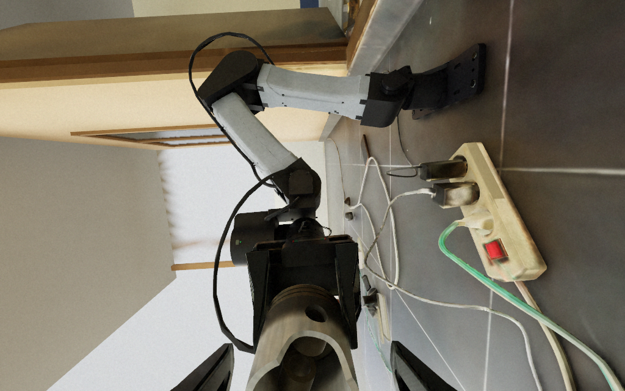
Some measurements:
- Is the gripper going to be short of the boxy charger at (453, 194) even after moving 280 mm in the direction it points? Return a boolean.
- false
- Compared with the jaws, is the cream power strip at (522, 257) on the left or the right? Use a full sentence.
- From the hand's current position, the cream power strip at (522, 257) is to the right.
- To grab the boxy charger at (453, 194), do I steer left or right? Use a full sentence.
- Relative to the end effector, the boxy charger at (453, 194) falls on the right.
- Give the horizontal offset in the image from the fingertips to the thin white cable at (525, 335). Use a full sentence.
- With respect to the gripper tips, the lateral displacement of the thin white cable at (525, 335) is 248 mm right.
- the point at (337, 363) relative to the jaws, all three axes please
Use a full sentence.
- Getting the fingertips onto the point at (337, 363) requires moving 15 mm right, 25 mm down and 19 mm forward.
- The gripper should point straight at the point at (367, 107). How far must it move in each in-plane direction? Use a full sentence.
- Centering the claw on the point at (367, 107) means moving it 95 mm right and 188 mm up.
